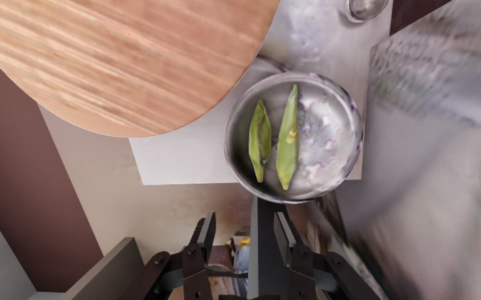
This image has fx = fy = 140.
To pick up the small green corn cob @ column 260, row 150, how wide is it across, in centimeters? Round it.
Something like 5 centimeters.
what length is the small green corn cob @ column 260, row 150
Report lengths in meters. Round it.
Probably 0.18 meters.
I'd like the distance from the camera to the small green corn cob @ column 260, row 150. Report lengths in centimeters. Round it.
30 centimeters.
